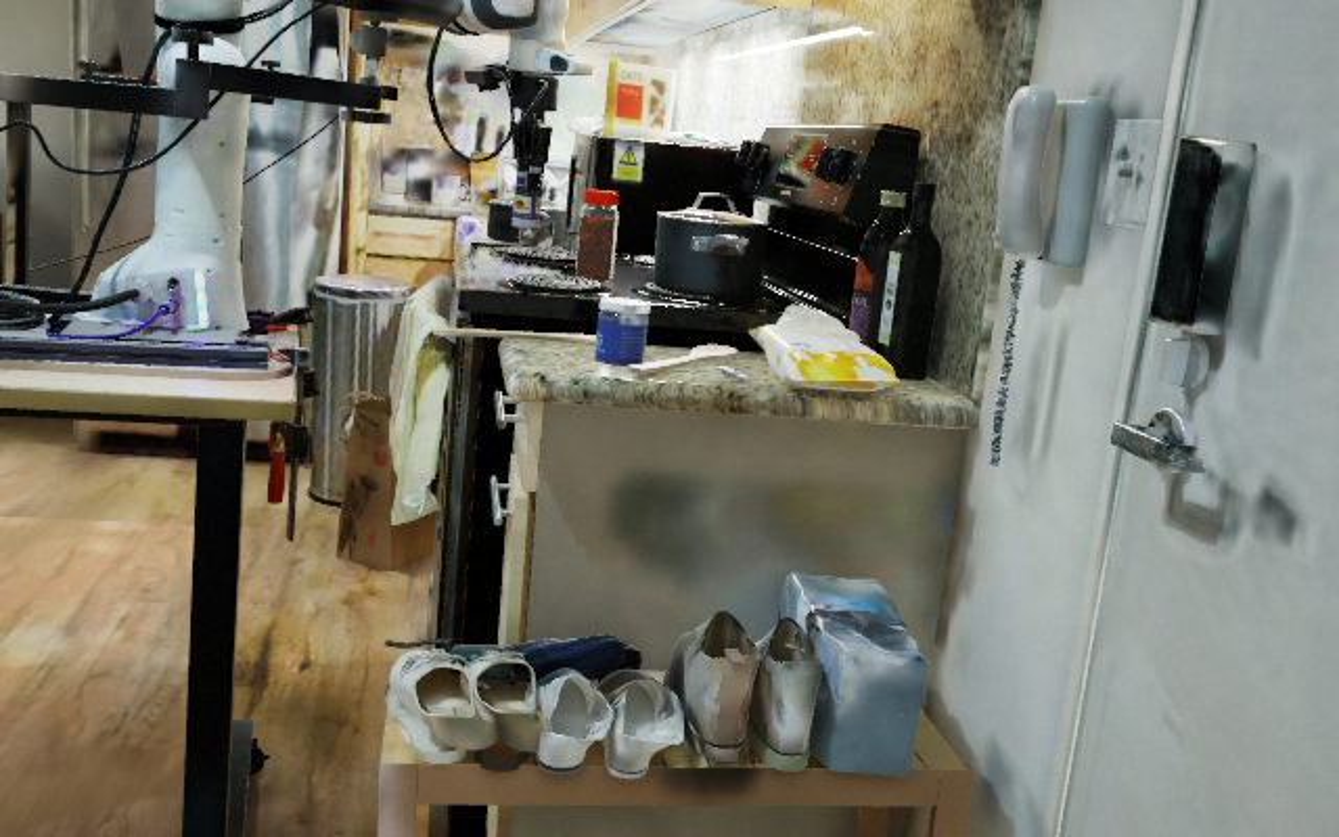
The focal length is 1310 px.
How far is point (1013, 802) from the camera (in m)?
1.57
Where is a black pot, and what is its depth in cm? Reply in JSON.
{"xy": [735, 256], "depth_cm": 199.8}
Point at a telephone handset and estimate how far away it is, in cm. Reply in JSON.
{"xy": [1028, 216], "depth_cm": 148.7}
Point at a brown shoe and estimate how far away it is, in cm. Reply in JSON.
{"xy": [720, 714], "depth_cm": 149.4}
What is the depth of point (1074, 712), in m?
1.42
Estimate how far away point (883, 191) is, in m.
1.87
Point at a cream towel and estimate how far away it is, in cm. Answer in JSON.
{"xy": [425, 444], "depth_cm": 198.0}
